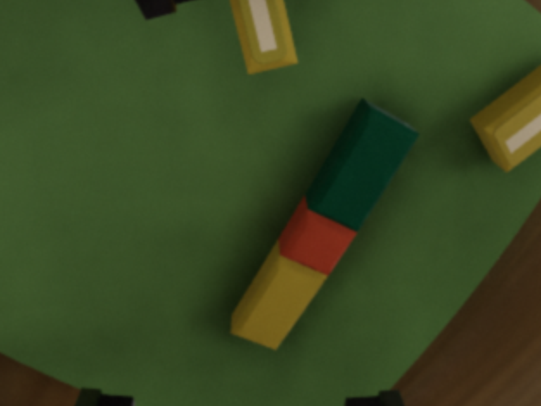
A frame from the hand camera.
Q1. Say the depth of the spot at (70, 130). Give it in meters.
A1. Approximately 0.126 m.

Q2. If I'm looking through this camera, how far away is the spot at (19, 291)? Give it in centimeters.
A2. Approximately 15.0 cm.

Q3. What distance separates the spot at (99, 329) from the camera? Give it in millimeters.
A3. Approximately 157 mm.

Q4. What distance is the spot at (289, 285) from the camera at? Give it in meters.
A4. Approximately 0.136 m.

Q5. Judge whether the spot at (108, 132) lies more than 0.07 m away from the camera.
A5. Yep.

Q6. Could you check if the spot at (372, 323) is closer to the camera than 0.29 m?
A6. Yep.

